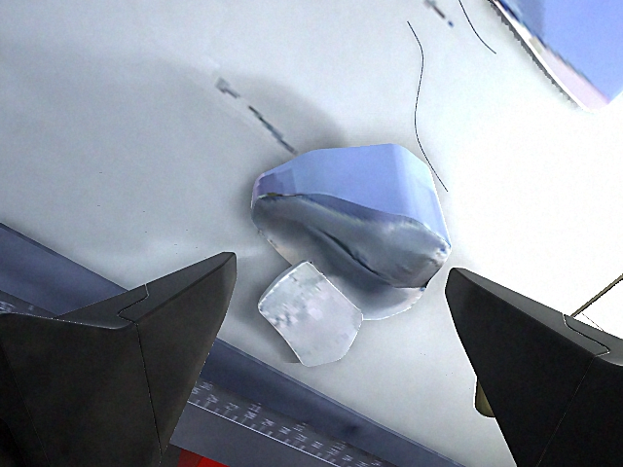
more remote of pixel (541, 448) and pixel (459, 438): pixel (459, 438)
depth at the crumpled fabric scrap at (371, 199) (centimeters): 8.6
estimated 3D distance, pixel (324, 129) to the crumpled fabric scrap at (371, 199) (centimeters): 3.0
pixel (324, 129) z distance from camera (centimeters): 10.0
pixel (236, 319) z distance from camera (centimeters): 12.9
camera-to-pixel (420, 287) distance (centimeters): 11.0
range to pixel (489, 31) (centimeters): 9.1
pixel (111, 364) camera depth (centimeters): 5.2
